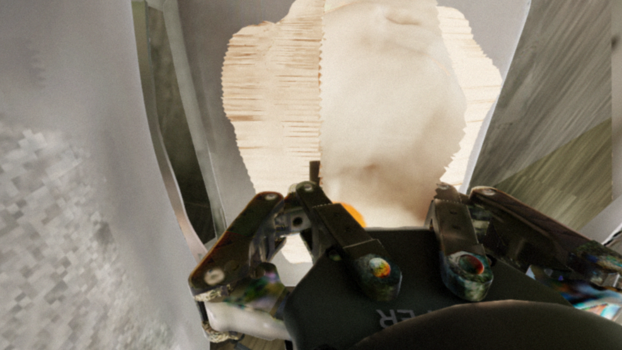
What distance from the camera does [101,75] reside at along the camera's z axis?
163mm

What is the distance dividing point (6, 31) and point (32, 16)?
1.6 cm

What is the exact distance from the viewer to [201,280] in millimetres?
75

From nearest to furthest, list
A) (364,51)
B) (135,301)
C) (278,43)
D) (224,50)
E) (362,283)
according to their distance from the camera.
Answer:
(362,283) → (364,51) → (278,43) → (135,301) → (224,50)

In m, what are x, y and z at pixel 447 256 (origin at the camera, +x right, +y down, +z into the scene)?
(0.040, 0.024, 0.074)

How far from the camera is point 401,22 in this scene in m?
0.108

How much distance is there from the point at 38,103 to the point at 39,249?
0.067 m

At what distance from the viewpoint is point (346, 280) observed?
0.246ft

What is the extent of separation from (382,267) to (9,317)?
0.156 meters

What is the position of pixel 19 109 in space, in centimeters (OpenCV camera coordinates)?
(-12.5, -2.8, 10.9)

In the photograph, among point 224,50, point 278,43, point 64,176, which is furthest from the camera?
point 224,50

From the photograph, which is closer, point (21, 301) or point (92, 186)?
point (21, 301)

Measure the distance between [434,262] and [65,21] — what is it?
0.203 m

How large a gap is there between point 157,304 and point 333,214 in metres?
0.207

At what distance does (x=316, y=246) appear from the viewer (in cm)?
10.7

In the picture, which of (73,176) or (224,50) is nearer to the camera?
(73,176)

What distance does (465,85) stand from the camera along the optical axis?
185 millimetres

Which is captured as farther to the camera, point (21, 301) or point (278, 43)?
point (278, 43)

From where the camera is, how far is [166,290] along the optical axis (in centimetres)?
24.1

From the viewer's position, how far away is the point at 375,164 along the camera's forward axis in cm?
11.5

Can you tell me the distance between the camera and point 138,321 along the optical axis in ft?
0.612

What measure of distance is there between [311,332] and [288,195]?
76mm

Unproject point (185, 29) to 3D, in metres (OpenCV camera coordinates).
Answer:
(-0.126, -0.147, 0.256)
